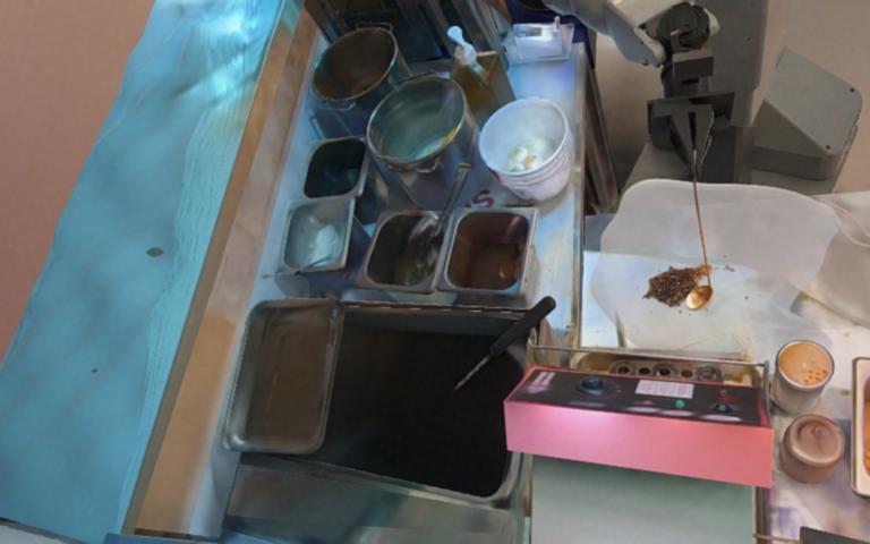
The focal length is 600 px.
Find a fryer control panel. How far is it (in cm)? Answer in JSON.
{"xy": [590, 413], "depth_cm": 59.8}
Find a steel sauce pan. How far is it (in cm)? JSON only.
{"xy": [499, 253], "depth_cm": 115.5}
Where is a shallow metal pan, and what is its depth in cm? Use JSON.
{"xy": [308, 332], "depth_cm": 109.7}
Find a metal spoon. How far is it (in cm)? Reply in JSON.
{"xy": [699, 295], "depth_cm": 82.3}
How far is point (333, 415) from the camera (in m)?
1.083
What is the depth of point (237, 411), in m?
1.061
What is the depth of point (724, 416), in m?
0.556
